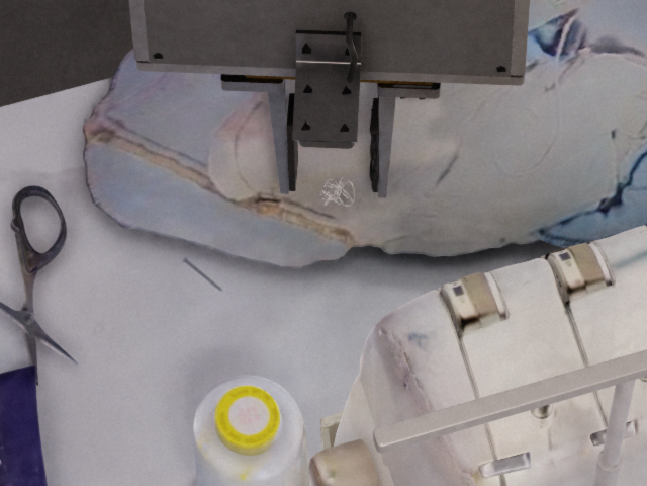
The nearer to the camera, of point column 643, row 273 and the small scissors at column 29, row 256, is point column 643, row 273.
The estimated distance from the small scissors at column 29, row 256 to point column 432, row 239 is 0.19 metres.
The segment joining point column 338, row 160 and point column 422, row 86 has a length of 0.12 metres.
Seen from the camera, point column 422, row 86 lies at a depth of 1.26 metres.
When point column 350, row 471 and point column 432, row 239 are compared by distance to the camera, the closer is point column 350, row 471.
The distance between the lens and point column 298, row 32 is 1.23 metres.
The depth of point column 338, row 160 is 1.37 metres.
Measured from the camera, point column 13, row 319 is 1.36 metres away.
